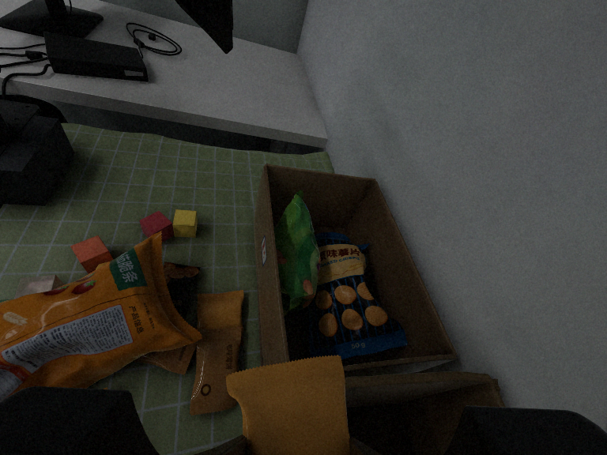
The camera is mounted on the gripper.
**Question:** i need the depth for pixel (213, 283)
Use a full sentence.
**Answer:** The depth of pixel (213, 283) is 43.2 cm.

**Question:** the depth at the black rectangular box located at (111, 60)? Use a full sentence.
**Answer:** The black rectangular box located at (111, 60) appears at a camera distance of 64.2 cm.

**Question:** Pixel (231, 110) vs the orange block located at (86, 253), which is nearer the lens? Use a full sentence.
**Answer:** Comparing pixel (231, 110) with the orange block located at (86, 253), the nearer to the camera is the orange block located at (86, 253).

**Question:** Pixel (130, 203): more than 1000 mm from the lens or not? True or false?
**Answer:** False

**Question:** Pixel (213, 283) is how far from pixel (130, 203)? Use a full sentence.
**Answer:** The Euclidean distance from pixel (130, 203) to pixel (213, 283) measures 22.4 cm.

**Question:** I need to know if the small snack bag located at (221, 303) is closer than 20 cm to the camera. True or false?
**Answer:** False

